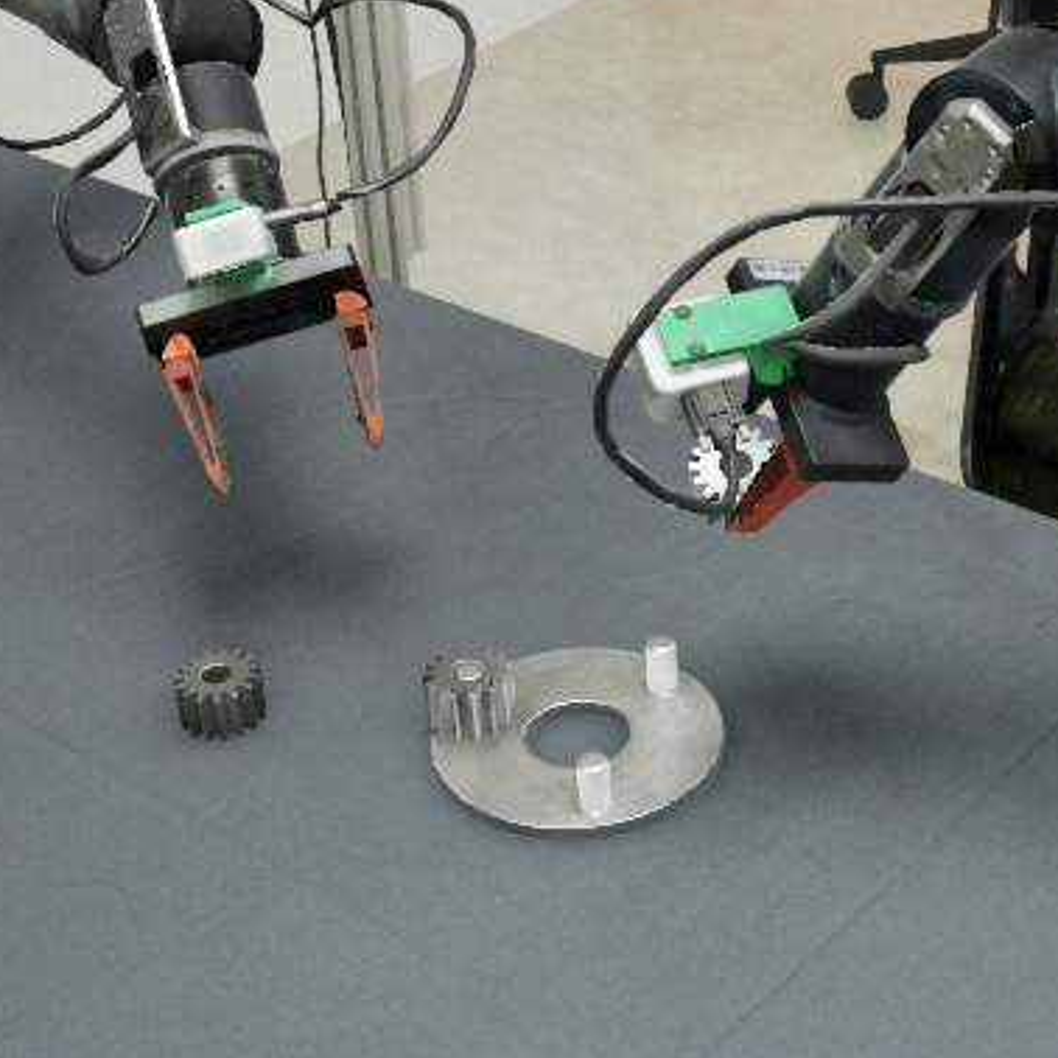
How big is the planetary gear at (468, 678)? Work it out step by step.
Actual size: about 4.3 cm
Opposite edges: (468, 644), (468, 733)
Size in the image = 733 - 644 = 89 px
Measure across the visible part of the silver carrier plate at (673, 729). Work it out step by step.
Actual size: about 13.6 cm
Opposite edges: (433, 764), (721, 724)
Size in the image = sqrt((721 - 433)^2 + (764 - 724)^2) = 291 px
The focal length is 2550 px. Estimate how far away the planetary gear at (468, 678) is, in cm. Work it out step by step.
Distance = focal length * actual size / size in the image = 2550 * 4.3 / 89 = 123.2 cm
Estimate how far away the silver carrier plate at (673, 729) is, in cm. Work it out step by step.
Distance = focal length * actual size / size in the image = 2550 * 13.6 / 291 = 119.2 cm
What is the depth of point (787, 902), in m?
1.101
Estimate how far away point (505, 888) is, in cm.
112.2
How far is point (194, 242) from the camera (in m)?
1.141
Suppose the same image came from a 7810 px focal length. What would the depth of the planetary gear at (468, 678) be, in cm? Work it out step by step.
Distance = focal length * actual size / size in the image = 7810 * 4.3 / 89 = 377.3 cm
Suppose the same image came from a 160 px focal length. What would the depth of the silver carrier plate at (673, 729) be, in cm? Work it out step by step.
Distance = focal length * actual size / size in the image = 160 * 13.6 / 291 = 7.5 cm
